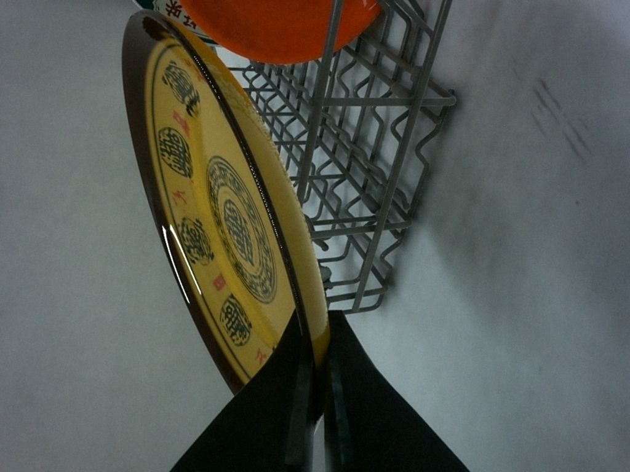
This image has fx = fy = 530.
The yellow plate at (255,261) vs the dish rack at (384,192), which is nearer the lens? the yellow plate
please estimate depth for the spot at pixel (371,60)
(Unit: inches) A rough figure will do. 15 inches
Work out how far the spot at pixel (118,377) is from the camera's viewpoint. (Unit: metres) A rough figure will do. 0.49 metres
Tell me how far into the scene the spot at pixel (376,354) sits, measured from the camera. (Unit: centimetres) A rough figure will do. 41 centimetres
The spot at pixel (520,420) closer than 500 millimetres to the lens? yep
